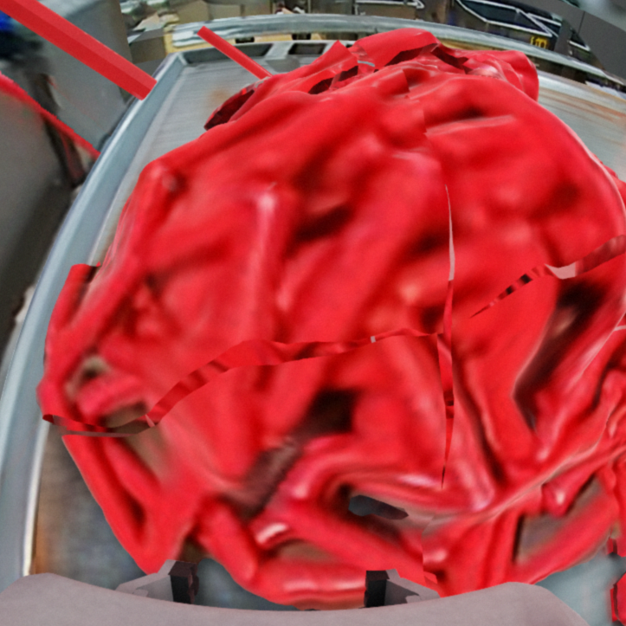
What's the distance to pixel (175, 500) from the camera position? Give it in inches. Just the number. 6.0
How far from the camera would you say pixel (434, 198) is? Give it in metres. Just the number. 0.108
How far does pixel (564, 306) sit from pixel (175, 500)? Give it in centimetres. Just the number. 17.8
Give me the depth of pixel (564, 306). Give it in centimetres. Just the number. 10.4
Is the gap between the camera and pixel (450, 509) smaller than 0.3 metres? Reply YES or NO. YES
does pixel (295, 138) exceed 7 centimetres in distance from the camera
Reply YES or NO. YES
